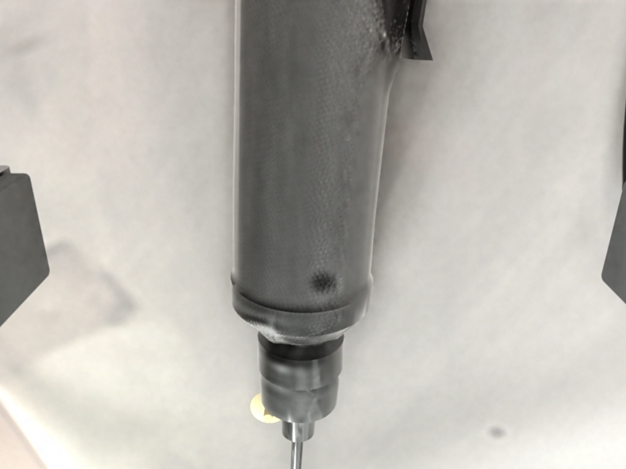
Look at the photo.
How far is the grey electric screwdriver located at <299, 302> located from point <334, 284>?
9 millimeters.

How far is point <349, 29> located from point <23, 251>?
70 millimeters.

How far is point <291, 261> located from point <238, 303>?
21 millimeters.

How far is point <625, 248> located from point <237, 213>?
80 millimeters.

Estimate the camera's range to the grey electric screwdriver located at <299, 302>.
124 millimeters.

point <237, 213> vs point <23, 251>, which is further away
Point <237, 213>.

